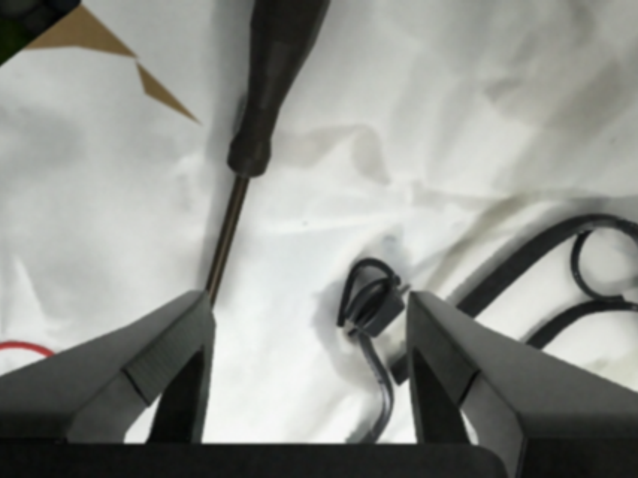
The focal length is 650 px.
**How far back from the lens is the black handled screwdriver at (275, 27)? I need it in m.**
Approximately 0.210 m

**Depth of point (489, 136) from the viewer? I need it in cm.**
Approximately 26.1 cm

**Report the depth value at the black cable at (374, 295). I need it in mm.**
Approximately 282 mm

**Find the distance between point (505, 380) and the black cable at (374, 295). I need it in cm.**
Approximately 19.3 cm

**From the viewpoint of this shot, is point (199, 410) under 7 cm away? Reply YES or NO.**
NO

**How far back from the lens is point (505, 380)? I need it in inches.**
Approximately 3.5 in

